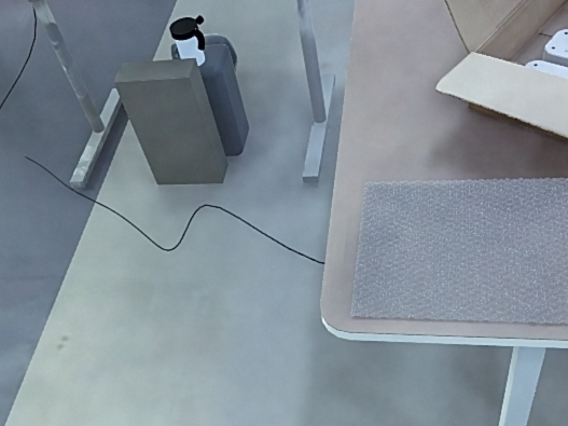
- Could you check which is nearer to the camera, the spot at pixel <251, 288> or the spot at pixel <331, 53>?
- the spot at pixel <251, 288>
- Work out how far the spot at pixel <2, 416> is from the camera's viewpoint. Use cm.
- 195 cm
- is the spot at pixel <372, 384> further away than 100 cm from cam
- yes
